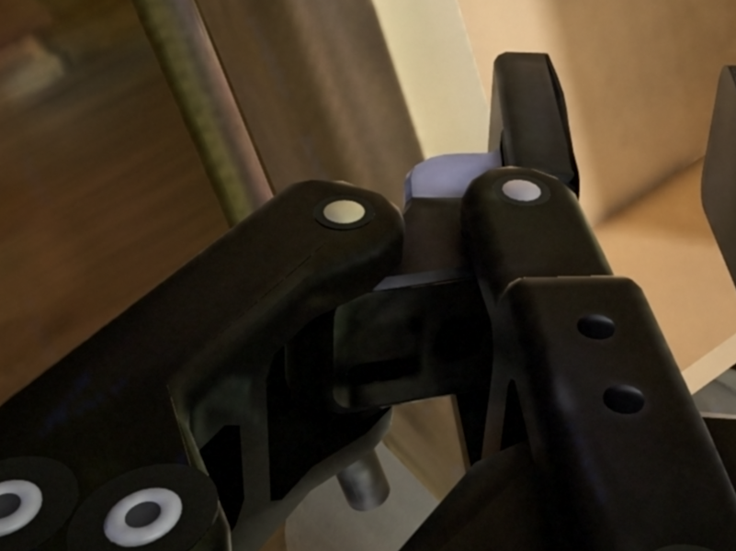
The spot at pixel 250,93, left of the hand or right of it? The spot at pixel 250,93? left.
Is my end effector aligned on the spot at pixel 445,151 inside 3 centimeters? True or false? false
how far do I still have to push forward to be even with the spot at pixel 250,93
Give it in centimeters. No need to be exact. Approximately 15 centimeters.
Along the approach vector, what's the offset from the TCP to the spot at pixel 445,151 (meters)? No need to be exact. The spot at pixel 445,151 is 0.06 meters ahead.
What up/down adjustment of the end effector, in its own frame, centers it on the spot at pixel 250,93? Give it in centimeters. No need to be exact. Shift 7 centimeters down.
